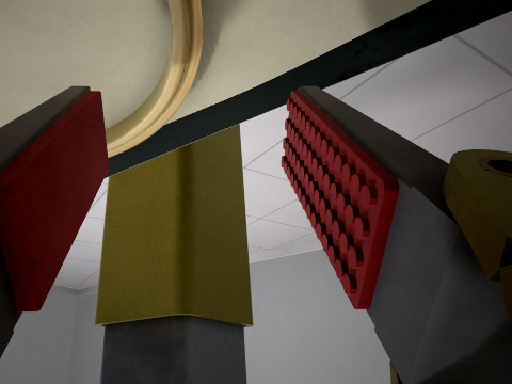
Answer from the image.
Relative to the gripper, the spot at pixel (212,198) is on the right.
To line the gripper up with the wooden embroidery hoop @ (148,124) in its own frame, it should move 2 centimeters left and 1 centimeter down.
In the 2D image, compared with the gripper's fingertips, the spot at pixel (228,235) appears lower.
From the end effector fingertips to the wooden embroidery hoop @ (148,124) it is 5 centimeters.
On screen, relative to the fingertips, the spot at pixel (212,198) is lower.
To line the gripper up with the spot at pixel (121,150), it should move 3 centimeters left and 3 centimeters down.
